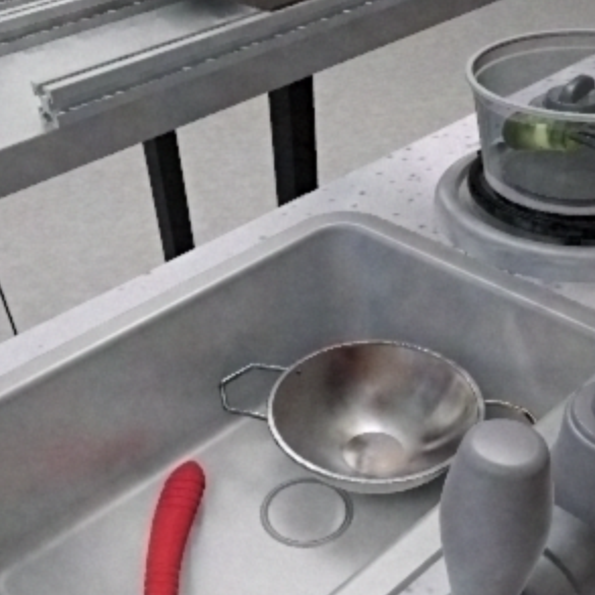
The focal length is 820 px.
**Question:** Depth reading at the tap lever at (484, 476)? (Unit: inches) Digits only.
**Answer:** 5.7

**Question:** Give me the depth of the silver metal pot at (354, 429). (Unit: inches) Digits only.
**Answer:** 15.5

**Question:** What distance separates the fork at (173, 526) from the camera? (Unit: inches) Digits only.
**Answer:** 13.3

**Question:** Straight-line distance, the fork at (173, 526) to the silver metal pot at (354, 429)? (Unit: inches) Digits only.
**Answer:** 4.0

